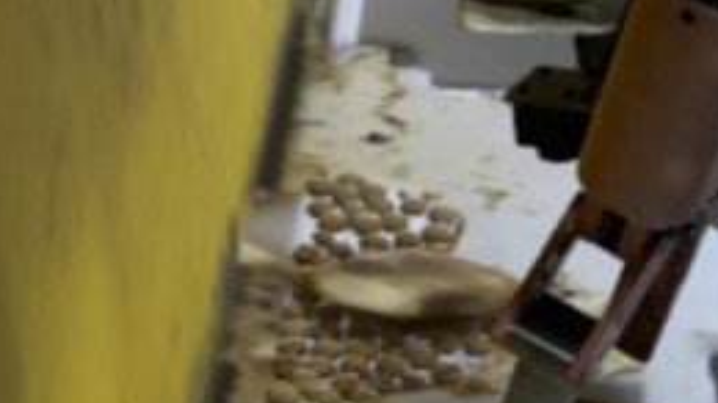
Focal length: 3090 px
Measured from the camera, the mottled tan disc at (443, 291) is 113.3cm away.
Measured from the camera, the point at (680, 56) is 92.5cm away.
The z-distance from the camera to the point at (595, 144) is 95.8cm.
The distance between the lens and the point at (542, 153) is 100.9cm.
From where the picture was taken, the point at (550, 139) is about 100.0cm away.
